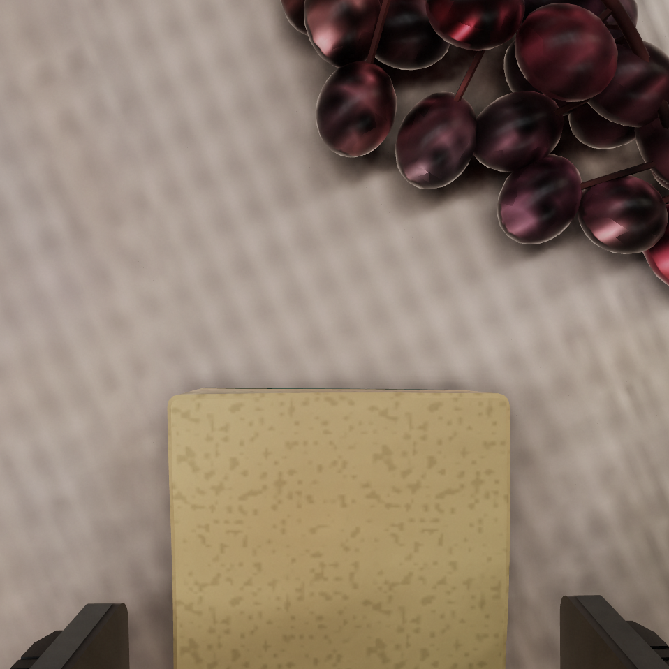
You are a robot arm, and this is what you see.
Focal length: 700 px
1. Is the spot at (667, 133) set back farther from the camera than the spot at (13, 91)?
no
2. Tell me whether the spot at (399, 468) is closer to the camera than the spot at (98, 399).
yes
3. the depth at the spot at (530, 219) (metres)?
0.148
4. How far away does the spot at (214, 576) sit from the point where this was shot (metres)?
0.135
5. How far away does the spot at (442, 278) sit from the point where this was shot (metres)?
0.166
